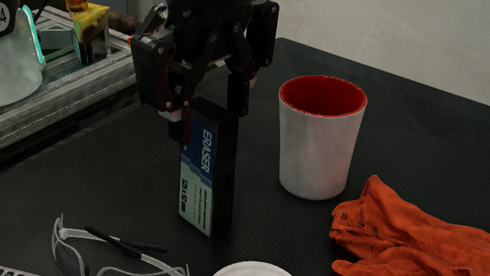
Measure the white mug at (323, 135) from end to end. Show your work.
Real size: about 13.4 cm
Edge pixels: (323, 76), (323, 200)
Apparent size = 200 - 76 = 124 px
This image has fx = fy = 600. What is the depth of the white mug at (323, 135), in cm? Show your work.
Depth = focal length * real size / apparent size = 600 * 13.4 / 124 = 64.8 cm
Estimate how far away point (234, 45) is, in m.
0.497
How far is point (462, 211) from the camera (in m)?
0.641
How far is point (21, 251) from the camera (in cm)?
56.3
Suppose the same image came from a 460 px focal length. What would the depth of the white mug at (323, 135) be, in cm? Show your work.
Depth = focal length * real size / apparent size = 460 * 13.4 / 124 = 49.7 cm
